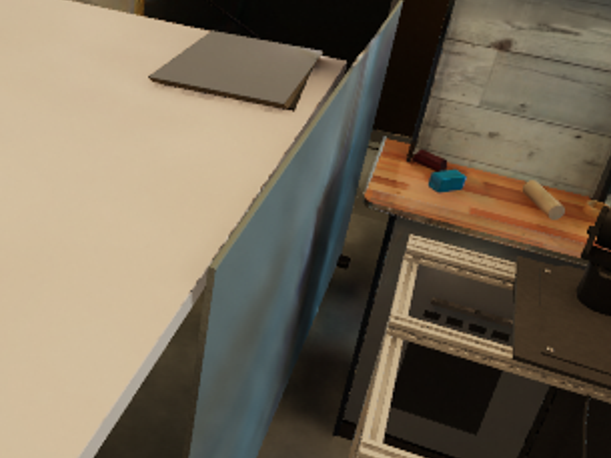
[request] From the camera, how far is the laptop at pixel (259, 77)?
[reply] 1.16 m.
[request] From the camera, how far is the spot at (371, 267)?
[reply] 2.10 m.
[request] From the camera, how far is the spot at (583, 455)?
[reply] 0.77 m.
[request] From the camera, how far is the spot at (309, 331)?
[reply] 1.80 m.
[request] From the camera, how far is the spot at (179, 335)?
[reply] 1.69 m.
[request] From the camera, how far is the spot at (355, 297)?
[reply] 1.96 m.
